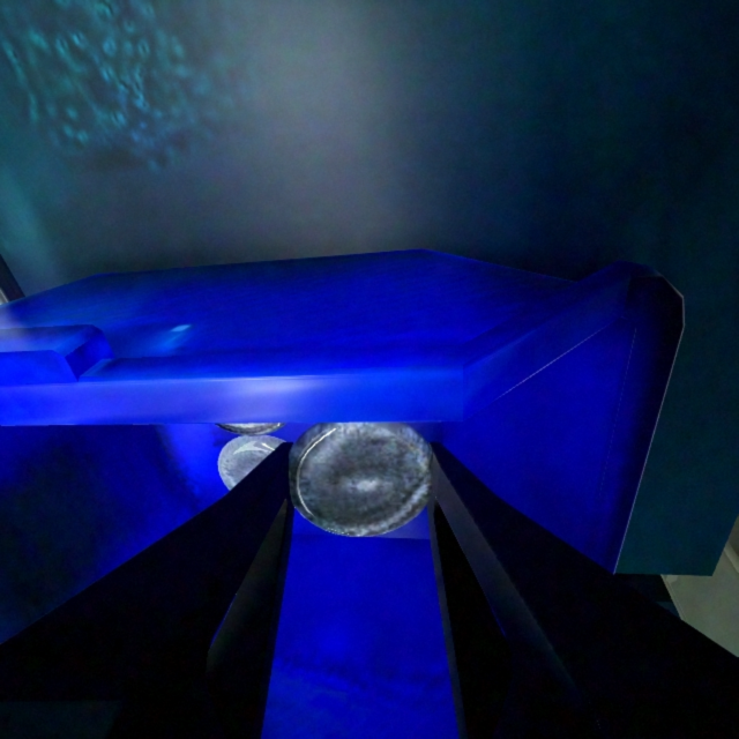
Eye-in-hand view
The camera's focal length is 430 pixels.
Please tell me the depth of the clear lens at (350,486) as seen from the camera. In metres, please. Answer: It's about 0.107 metres away.
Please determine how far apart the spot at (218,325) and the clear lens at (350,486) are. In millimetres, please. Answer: approx 52 millimetres
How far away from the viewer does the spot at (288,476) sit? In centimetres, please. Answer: Roughly 10.4 centimetres.
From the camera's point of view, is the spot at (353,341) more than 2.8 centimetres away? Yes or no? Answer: Yes
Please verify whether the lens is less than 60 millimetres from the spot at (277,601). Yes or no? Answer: No
